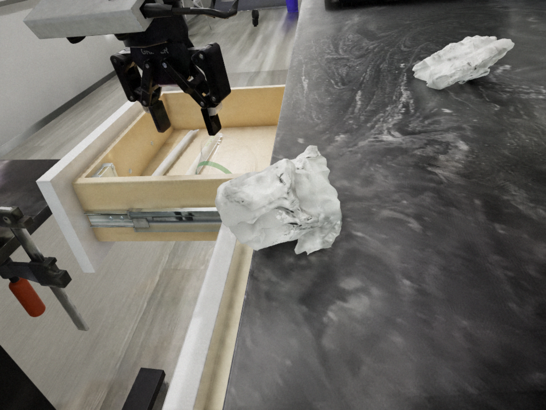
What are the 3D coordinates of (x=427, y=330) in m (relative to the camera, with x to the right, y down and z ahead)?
(0.076, 0.062, 0.188)

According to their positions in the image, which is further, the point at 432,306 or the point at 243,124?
the point at 243,124

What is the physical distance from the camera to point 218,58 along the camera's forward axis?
0.41 metres

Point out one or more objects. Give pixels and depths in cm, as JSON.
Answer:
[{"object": "white wrapped straw", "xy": [181, 146], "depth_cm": 71.6}]

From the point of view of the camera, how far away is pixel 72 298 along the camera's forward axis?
1412mm

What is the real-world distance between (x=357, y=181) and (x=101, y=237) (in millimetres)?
403

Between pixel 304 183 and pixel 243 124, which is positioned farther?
pixel 243 124

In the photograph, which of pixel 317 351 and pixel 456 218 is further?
pixel 456 218

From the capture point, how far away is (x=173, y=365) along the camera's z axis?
1.15m

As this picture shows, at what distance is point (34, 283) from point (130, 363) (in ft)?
2.06

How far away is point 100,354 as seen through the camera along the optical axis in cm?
120.3

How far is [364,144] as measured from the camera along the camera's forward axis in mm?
354

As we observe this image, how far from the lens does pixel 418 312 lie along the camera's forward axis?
0.646 feet

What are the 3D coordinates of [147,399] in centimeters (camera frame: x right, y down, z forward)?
(-32.2, 50.1, 97.9)

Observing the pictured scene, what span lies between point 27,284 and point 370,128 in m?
0.53

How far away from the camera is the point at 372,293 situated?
0.21 m

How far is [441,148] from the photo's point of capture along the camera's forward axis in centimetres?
33.6

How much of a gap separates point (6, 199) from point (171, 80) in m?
0.32
